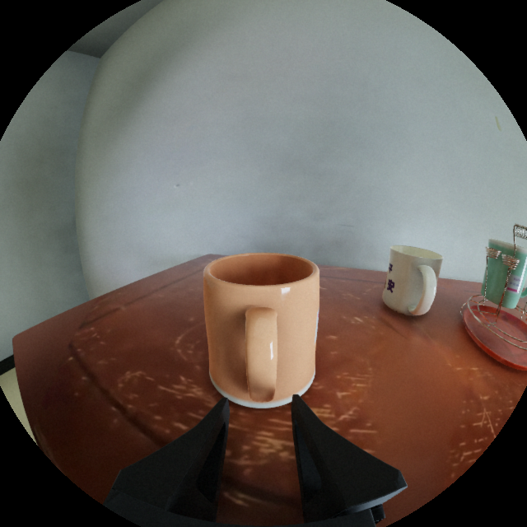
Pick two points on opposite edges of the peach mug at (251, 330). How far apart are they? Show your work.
Physical size ≈ 7.6 cm
Opposite edges: (206, 330), (317, 330)
Size in pixels = 317 - 206 = 111 px
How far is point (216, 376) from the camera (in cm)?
13.8
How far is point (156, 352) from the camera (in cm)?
17.9
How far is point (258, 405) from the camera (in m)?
0.123
